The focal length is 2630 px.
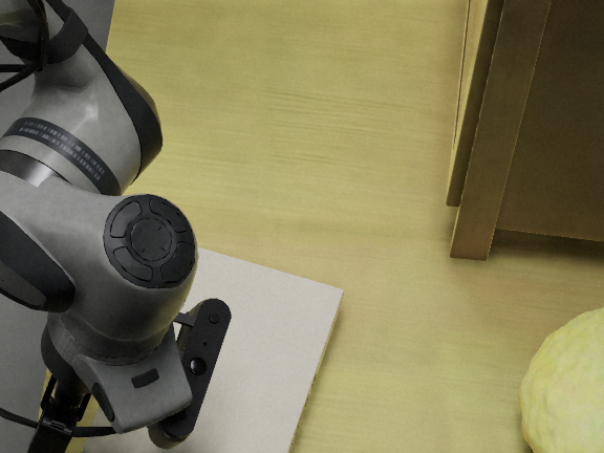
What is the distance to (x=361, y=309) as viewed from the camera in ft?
7.572

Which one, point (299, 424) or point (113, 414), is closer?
point (113, 414)

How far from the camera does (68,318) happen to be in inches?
76.57

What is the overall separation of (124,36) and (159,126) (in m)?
0.493

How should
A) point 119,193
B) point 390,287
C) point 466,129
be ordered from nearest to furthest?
1. point 119,193
2. point 466,129
3. point 390,287

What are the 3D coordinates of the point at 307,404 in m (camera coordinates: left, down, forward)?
(-0.005, 0.153, 2.264)

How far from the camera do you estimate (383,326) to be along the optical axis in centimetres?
230.2

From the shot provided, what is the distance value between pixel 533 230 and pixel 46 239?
0.559 meters

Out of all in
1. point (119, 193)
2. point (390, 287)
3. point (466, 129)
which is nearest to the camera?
point (119, 193)

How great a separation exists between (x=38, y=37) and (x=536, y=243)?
646mm

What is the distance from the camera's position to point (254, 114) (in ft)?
7.854

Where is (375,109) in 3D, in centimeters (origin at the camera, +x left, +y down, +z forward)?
(-6.7, -10.7, 240.3)

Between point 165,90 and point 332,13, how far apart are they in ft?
0.581

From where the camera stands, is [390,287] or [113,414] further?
[390,287]

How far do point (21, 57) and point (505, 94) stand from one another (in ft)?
1.328

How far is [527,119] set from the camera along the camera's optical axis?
6.926ft

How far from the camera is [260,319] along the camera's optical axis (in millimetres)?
2255

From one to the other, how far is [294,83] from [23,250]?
59.0cm

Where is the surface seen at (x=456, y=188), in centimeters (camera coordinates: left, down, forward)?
(-13.1, -3.2, 223.5)

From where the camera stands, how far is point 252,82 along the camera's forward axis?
241.0 centimetres

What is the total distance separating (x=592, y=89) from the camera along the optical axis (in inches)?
81.14

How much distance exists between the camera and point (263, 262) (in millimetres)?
2325
